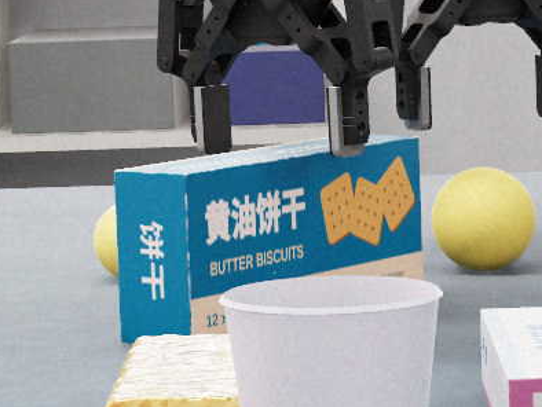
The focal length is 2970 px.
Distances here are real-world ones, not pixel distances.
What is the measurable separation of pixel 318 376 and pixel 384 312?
32 millimetres

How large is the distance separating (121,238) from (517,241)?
1.012ft

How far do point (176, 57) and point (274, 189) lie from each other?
0.358 feet

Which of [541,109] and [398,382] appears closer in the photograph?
[398,382]

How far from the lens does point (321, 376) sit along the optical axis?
41.19 inches

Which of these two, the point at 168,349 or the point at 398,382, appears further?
the point at 168,349

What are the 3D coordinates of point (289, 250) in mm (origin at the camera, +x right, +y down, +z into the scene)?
(10, 25, 1576)

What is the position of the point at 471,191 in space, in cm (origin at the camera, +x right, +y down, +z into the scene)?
(11.8, -0.7, 174.9)

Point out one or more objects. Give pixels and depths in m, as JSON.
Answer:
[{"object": "yellow ball", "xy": [476, 217], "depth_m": 1.743}]

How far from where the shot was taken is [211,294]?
1.527m

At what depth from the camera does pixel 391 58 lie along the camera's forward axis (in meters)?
1.550

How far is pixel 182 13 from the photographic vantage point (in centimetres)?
162.3

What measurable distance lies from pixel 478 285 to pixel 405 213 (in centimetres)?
8.5

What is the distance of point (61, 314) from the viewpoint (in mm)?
1660

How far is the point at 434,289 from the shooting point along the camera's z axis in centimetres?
108.7

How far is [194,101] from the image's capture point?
1618mm

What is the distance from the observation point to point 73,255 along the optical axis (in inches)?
75.05

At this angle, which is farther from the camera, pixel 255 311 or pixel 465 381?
pixel 465 381
